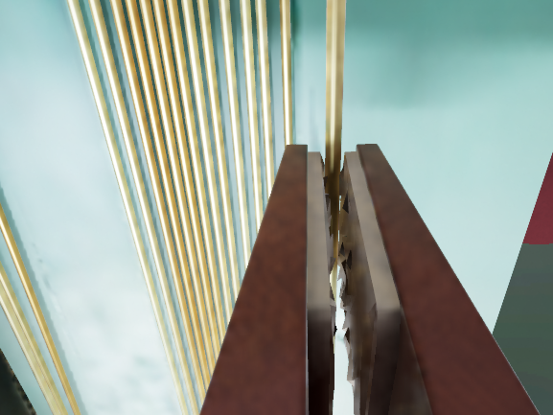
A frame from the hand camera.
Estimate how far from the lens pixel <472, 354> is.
~2.7 cm.

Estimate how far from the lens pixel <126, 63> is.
~11.2 cm.

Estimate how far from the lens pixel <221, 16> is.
~10.5 cm.

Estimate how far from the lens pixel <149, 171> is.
~12.5 cm.

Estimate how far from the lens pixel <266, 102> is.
~11.3 cm.

